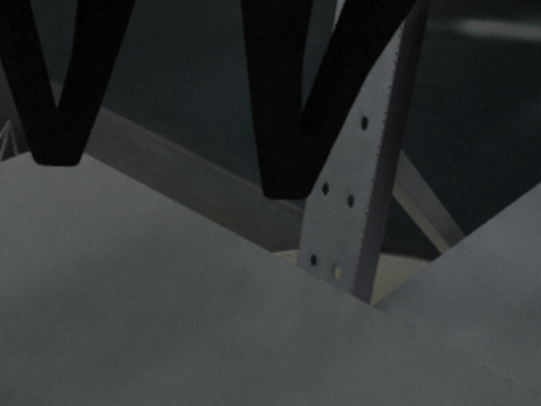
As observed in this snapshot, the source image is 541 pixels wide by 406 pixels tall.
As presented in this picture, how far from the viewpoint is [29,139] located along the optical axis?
290 millimetres

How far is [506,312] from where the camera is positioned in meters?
0.815

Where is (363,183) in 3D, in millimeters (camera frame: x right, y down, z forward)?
(64, -14, 741)

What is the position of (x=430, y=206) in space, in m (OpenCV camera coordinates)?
(0.130, 0.003, 0.879)

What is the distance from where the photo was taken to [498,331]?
79.4 cm

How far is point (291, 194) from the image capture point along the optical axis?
0.809ft

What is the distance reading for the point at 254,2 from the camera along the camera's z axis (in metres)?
0.225

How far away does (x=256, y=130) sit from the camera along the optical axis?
238 millimetres

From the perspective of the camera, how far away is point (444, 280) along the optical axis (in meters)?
0.842

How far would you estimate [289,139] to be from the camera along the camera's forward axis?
0.787ft

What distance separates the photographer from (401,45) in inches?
27.07

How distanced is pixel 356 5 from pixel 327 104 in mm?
26

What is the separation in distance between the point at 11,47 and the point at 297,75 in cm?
8.8

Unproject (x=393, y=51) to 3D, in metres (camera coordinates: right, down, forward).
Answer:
(0.079, -0.097, 0.690)

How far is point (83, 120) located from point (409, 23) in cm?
41.8
